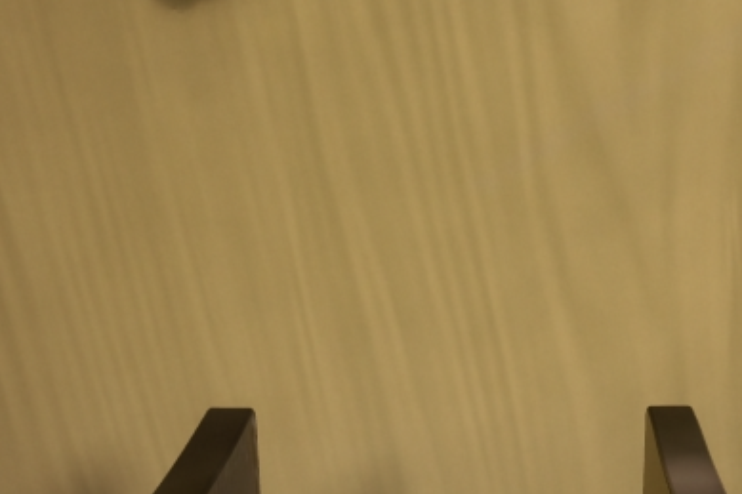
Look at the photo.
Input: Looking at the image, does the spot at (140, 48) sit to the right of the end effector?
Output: No.
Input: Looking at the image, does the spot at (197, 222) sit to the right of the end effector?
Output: No.
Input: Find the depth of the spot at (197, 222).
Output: Around 225 mm.
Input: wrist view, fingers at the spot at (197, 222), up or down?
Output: Up.
